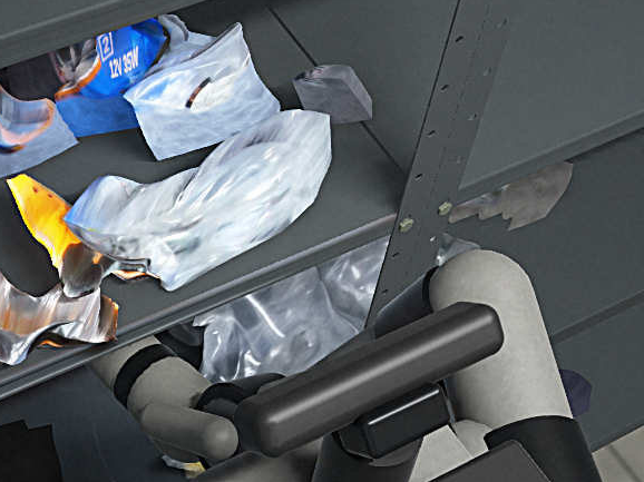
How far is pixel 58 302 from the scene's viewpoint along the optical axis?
1374 millimetres

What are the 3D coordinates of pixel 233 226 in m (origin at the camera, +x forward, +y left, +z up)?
(1.469, 0.074, 0.012)

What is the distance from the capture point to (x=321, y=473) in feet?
3.648

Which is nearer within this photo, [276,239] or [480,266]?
[480,266]

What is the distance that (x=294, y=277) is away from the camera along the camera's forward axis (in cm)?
184.6

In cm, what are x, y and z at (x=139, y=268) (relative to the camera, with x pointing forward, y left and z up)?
(141.9, 14.6, -2.2)

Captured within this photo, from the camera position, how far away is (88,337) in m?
1.384

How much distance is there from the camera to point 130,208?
141.3 centimetres

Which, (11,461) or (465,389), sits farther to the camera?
(11,461)

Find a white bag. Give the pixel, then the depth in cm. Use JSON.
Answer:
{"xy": [223, 190], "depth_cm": 145.0}

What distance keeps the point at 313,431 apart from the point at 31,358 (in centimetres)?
42.1

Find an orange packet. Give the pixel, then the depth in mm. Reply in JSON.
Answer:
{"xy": [89, 271], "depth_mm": 1382}

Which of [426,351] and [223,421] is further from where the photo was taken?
[223,421]

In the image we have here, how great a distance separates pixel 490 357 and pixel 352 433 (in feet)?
0.733

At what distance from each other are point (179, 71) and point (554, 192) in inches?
28.86

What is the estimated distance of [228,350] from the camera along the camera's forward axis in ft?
5.918

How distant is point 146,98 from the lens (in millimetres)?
1468

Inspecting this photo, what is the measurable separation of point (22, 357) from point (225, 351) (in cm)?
47.0

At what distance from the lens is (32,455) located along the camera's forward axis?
1.708 meters
